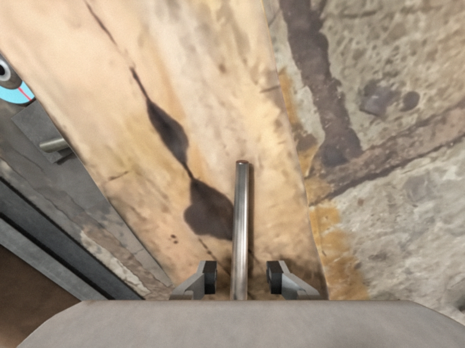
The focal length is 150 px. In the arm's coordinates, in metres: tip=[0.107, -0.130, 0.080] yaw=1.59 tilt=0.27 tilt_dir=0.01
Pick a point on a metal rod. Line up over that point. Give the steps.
Metal rod: at (242, 247)
Going straight down, the gripper lands at: (241, 258)
Error right in the image: about 0.000 m
Error up in the image: about 0.013 m
Image right, in the arm's axes = (cos(yaw), sin(yaw)) = (cos(1.59), sin(1.59)) = (-0.019, 1.000)
Image up, in the arm's axes = (-sin(yaw), cos(yaw)) = (-1.000, -0.019)
Move = error right * image right + error up * image up = 0.000 * (-0.019, 1.000) + 0.013 * (-1.000, -0.019) = (-0.013, 0.000) m
New position = tip + move = (0.107, -0.130) + (-0.013, 0.000) = (0.094, -0.130) m
Length of the move = sqrt((-0.013)^2 + 0.000^2) = 0.013 m
Lined up to begin with (within 0.02 m)? 0.013 < 0.02, so yes
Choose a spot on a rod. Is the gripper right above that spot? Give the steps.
Rod: at (54, 146)
Going straight down, the gripper lands at: (241, 258)
Error right in the image: about -0.284 m
Error up in the image: about 0.084 m
Image right, in the arm's axes = (cos(yaw), sin(yaw)) = (cos(1.59), sin(1.59)) = (-0.019, 1.000)
Image up, in the arm's axes = (-sin(yaw), cos(yaw)) = (-1.000, -0.019)
Move = error right * image right + error up * image up = -0.284 * (-0.019, 1.000) + 0.084 * (-1.000, -0.019) = (-0.079, -0.286) m
New position = tip + move = (0.107, -0.130) + (-0.079, -0.286) = (0.028, -0.416) m
Length of the move = sqrt((-0.079)^2 + (-0.286)^2) = 0.297 m
Lined up (within 0.02 m)? 0.297 >= 0.02, so no
